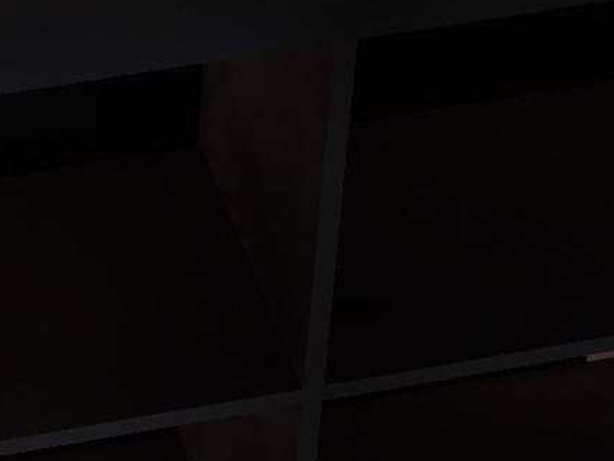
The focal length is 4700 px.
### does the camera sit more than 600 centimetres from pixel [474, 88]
no

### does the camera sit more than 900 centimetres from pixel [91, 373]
no

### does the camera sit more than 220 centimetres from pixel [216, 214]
yes

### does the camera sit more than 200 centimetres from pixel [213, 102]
yes

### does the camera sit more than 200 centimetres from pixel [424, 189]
yes

